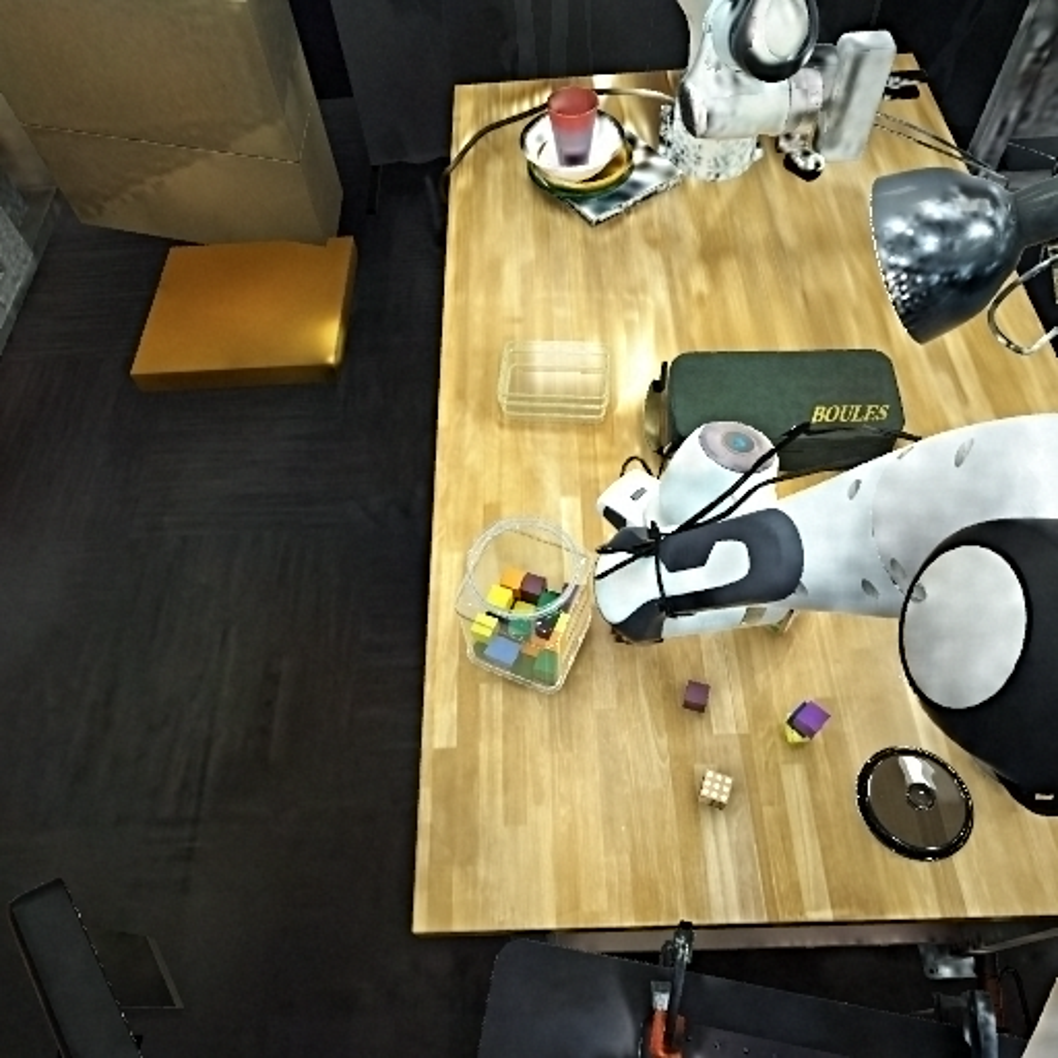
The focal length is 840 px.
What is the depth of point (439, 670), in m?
1.025
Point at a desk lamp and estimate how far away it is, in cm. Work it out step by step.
Location: (951, 228)
Opposite edges: (963, 172), (963, 324)
Apparent size = 324 - 172 = 152 px
Actual size: about 12.6 cm
Distance = focal length * actual size / apparent size = 840 * 12.6 / 152 = 69.6 cm
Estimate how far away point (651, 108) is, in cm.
161.2
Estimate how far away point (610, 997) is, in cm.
79.4
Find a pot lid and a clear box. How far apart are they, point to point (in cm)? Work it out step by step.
Pot lid: pixel (924, 829), depth: about 87.9 cm
Clear box: pixel (581, 385), depth: about 117.3 cm
Gap in the image plane: about 61.7 cm
Depth gap = 117.3 - 87.9 = 29.4 cm
Straight-line distance = sqrt(gap in the image plane^2 + depth gap^2) = sqrt(61.7^2 + 29.4^2) = 68.3 cm
